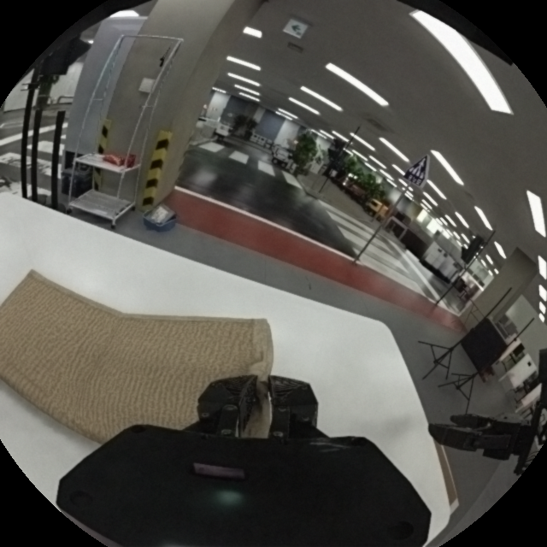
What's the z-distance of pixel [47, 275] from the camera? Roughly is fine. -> 22 centimeters
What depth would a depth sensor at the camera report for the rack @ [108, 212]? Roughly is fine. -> 145 centimeters
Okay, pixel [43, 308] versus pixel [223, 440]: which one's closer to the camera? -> pixel [223, 440]
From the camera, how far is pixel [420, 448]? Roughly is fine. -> 28 centimeters
